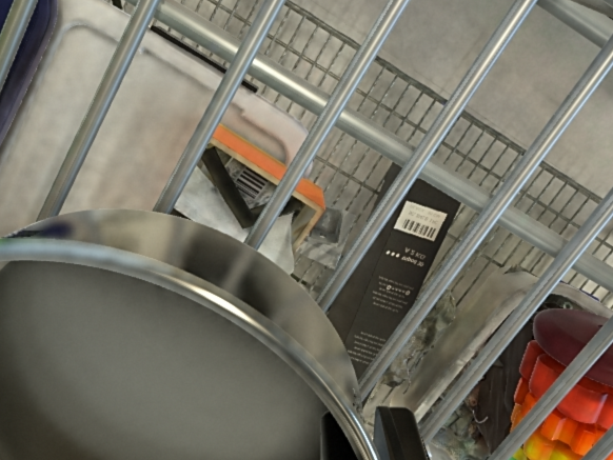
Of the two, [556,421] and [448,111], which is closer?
[448,111]

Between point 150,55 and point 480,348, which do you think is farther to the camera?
point 480,348

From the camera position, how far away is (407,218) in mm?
606

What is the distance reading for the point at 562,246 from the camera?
0.115m

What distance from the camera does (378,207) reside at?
0.108 m

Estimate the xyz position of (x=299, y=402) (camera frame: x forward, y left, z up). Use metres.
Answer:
(0.106, 0.001, -0.035)

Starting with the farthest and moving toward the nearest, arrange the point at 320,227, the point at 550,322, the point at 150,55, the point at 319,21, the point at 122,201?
the point at 320,227
the point at 319,21
the point at 550,322
the point at 122,201
the point at 150,55

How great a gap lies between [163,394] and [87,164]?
481 millimetres

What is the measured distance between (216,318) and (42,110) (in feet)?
1.649

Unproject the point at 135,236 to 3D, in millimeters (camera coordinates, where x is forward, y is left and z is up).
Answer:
(78, 26, -1)

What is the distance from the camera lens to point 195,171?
1.597 ft

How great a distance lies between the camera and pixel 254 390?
0.106 meters

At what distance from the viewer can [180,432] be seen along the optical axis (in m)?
0.111

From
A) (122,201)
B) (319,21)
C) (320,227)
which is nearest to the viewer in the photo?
(122,201)

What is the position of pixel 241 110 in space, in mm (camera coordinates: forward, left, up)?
(515, 65, 121)

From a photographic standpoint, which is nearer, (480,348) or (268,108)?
(268,108)

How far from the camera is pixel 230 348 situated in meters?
0.103

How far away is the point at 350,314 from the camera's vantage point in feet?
2.200

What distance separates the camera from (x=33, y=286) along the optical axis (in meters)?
0.101

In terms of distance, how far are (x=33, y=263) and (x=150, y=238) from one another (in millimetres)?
36

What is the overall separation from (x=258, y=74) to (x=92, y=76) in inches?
18.38

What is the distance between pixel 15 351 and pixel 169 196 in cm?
4.6
